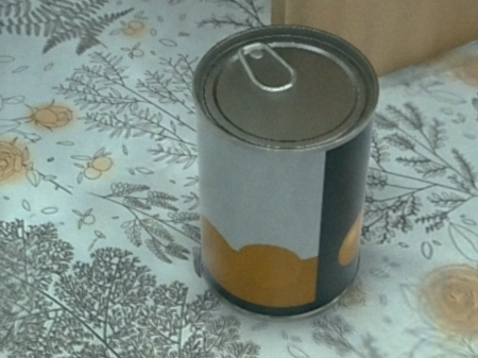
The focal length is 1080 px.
the tin can grasp width	3 in
the tin can tip-to-tip length	5 in
depth at the tin can	17 in
